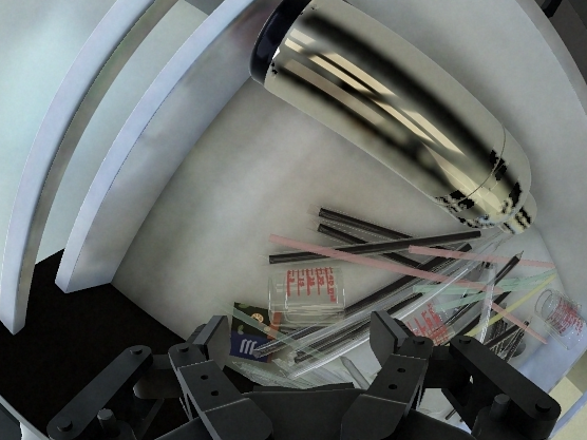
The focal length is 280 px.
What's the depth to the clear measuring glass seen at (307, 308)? 17.9 cm
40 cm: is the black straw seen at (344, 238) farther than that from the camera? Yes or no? No
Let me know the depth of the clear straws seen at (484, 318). 19.8 cm
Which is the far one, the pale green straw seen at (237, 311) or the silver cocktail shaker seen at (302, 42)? The pale green straw
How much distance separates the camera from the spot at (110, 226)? 17.3 cm
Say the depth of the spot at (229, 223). 20.7 cm
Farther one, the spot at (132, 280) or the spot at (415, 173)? The spot at (132, 280)
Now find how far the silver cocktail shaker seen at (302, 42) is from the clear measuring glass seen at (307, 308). 15.6 cm
